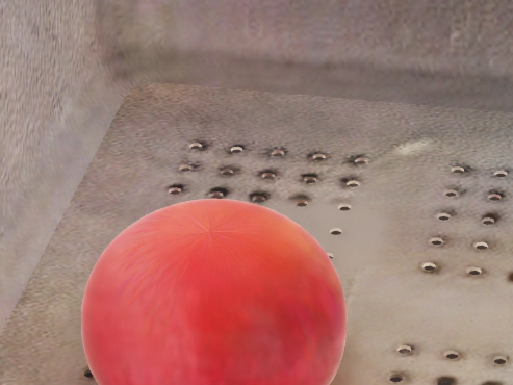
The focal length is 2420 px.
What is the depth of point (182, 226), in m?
0.596
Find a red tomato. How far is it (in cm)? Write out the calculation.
Pixel: (238, 272)
Edge pixels: (81, 311), (345, 302)
Apparent size = √((345 − 81)² + (311 − 302)²) = 264 px
Actual size ≈ 6.5 cm
Depth = focal length × actual size / apparent size = 2420 × 6.5 / 264 = 59.6 cm
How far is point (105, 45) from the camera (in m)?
0.754
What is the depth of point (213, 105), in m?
0.741
